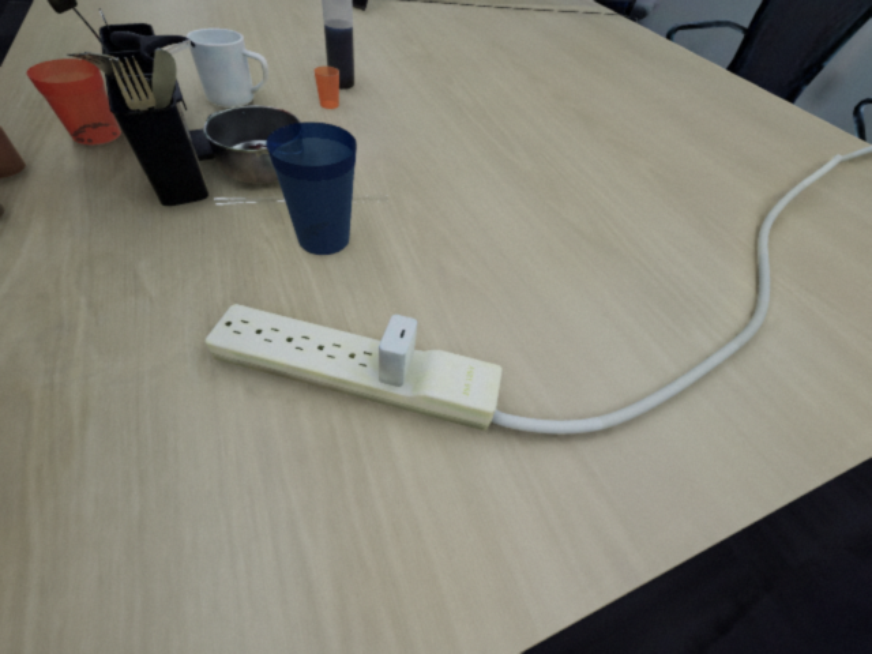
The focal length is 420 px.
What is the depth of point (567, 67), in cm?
97.1
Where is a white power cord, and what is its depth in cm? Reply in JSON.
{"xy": [621, 416], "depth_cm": 37.1}
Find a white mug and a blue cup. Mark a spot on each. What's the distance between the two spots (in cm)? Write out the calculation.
White mug: pixel (233, 81), depth: about 64.3 cm
Blue cup: pixel (300, 166), depth: about 38.0 cm
Difference in the image plane: about 29.8 cm
Depth difference = 64.3 - 38.0 = 26.3 cm
Total distance = sqrt(difference in the image plane^2 + depth difference^2) = sqrt(29.8^2 + 26.3^2) = 39.7 cm
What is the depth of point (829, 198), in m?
0.702
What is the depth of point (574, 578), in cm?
29.5
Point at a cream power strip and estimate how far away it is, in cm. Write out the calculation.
Position in the image: (465, 398)
Opposite edges: (216, 325), (497, 399)
Apparent size = sqrt((497 - 216)^2 + (399 - 325)^2) = 291 px
Real size: about 25.2 cm
Depth = focal length * real size / apparent size = 420 * 25.2 / 291 = 36.4 cm
